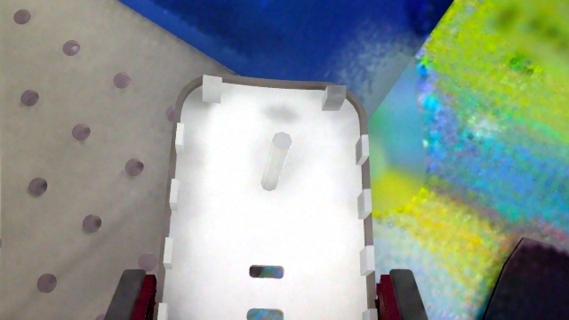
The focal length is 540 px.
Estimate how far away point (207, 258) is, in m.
0.135
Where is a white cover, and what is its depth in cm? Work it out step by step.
Position in the image: (270, 184)
Opposite edges: (265, 79), (265, 309)
Size in pixels = 309 - 79 = 230 px
Physical size ≈ 6.4 cm
Depth = focal length × physical size / size in pixels = 540 × 6.4 / 230 = 15.0 cm
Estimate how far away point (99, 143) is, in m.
0.195
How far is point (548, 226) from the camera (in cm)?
18.6
